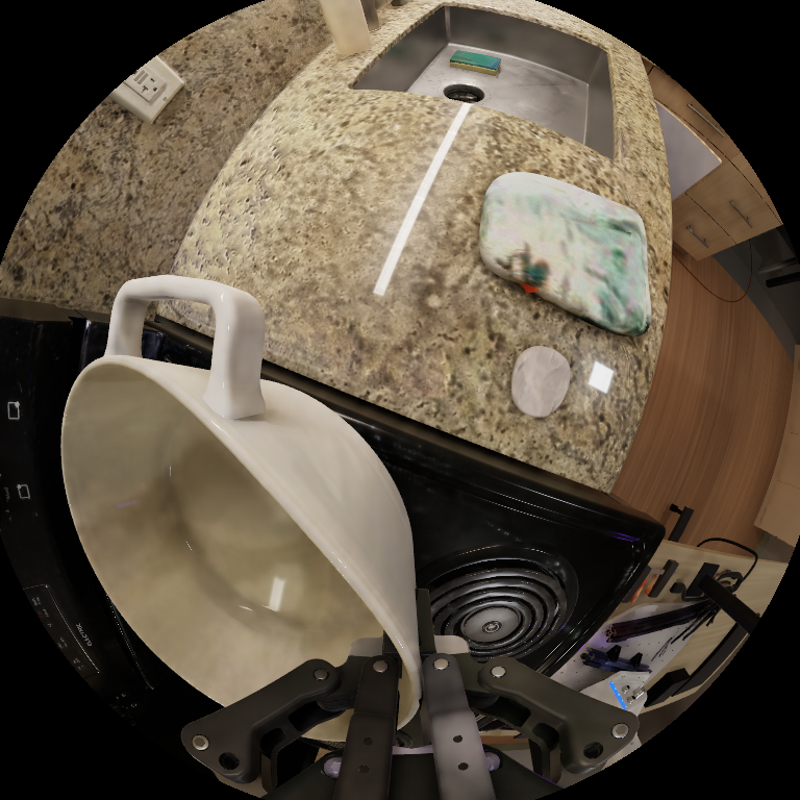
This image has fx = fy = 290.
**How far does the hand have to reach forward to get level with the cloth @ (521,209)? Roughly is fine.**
5 in

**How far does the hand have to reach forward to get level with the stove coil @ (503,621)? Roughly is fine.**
3 in

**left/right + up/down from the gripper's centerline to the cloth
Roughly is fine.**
Right 4 in and up 10 in

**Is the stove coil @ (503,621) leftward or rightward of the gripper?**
Right

